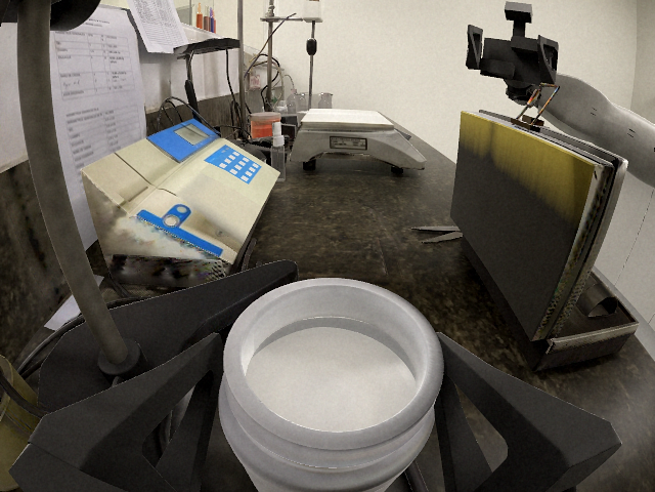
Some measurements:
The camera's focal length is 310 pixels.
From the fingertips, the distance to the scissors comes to 33.6cm.
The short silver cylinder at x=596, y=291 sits 20.2cm from the camera.
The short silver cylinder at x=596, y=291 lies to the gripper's right.
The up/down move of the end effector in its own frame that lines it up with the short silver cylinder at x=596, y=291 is 4.0cm down.
